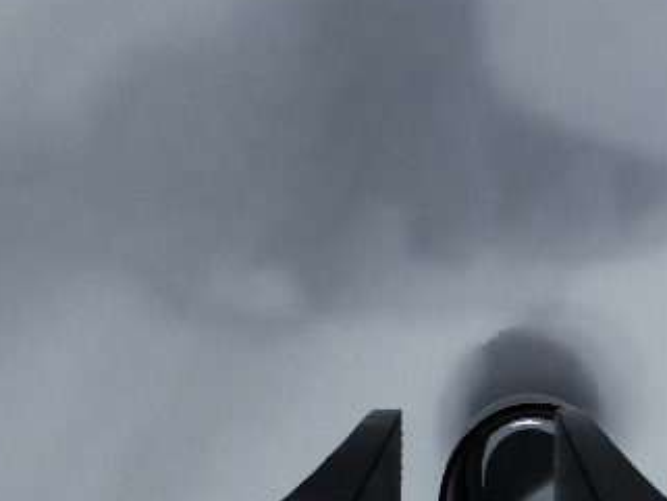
What distance separates the surface at column 194, row 265 from the camera? No need to be exact.

Approx. 21 cm.

please estimate depth for the surface at column 57, row 223
No need to be exact.

Approx. 22 cm.

Does the surface at column 188, row 71 fall at a range of less than 9 cm from the camera? Write 1 for yes and 0 for no.

0

What is the depth value of the surface at column 387, row 9? No need to be exact.

Approx. 19 cm.

Using depth, how far is the surface at column 194, row 265 from the surface at column 183, row 429? No need to be exact.

Approx. 5 cm.

What's the distance from my viewpoint to the surface at column 21, row 17? No need to be exact.

Approx. 23 cm.

Need depth of the surface at column 183, row 429 from the camera. No need to be exact.

Approx. 21 cm.

